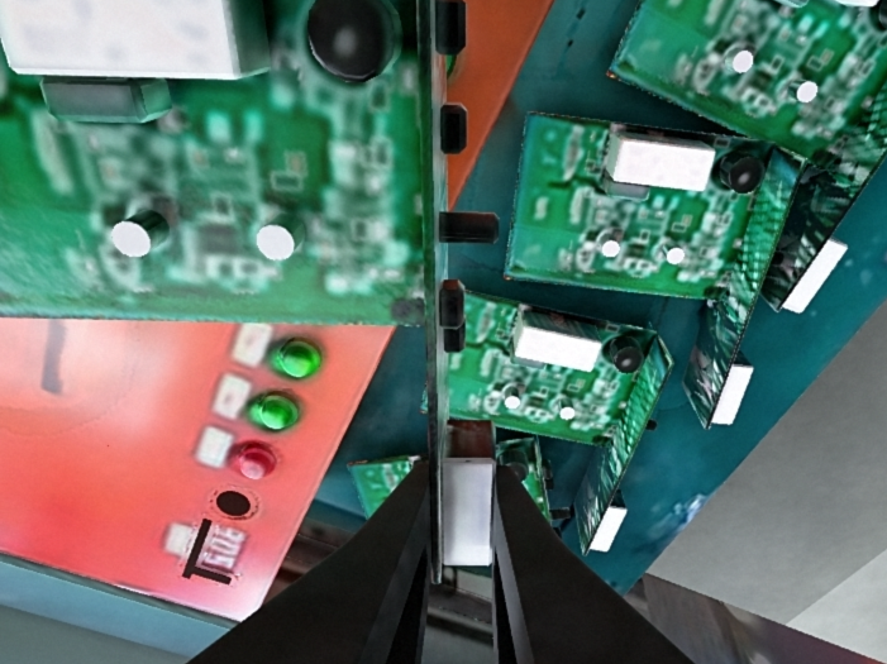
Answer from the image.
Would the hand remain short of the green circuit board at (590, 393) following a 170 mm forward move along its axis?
Nope.
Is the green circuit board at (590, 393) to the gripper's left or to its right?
Right.
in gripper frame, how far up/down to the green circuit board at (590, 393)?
55 mm down.
